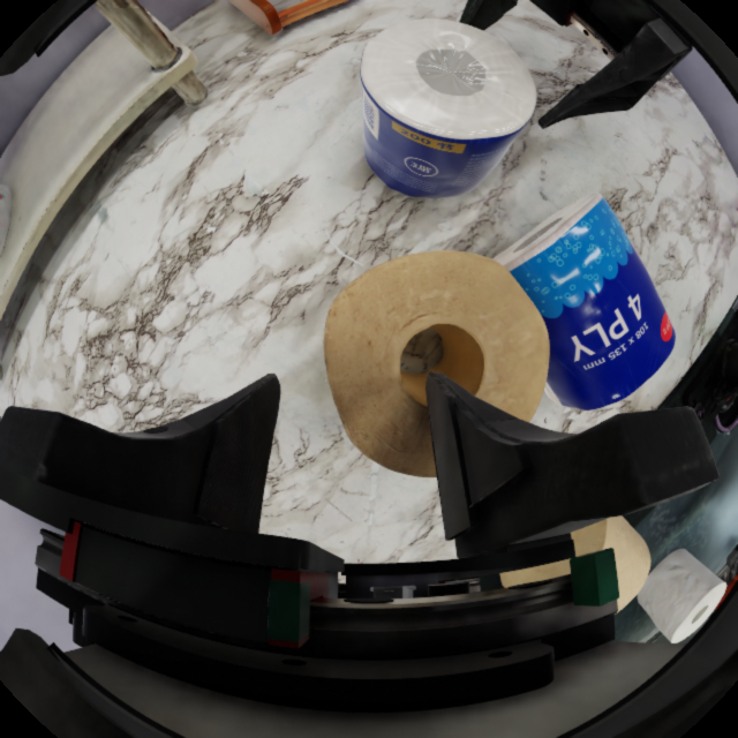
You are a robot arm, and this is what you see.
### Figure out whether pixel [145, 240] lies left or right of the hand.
Left.

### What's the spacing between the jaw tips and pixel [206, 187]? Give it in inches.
About 9.0 in.

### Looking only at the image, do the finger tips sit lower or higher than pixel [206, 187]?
Lower.

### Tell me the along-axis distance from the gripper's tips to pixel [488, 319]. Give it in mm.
About 21 mm.

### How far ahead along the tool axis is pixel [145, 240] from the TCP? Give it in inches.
About 6.2 in.

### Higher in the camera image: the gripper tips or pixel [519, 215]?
Pixel [519, 215].

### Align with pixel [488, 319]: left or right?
Right.

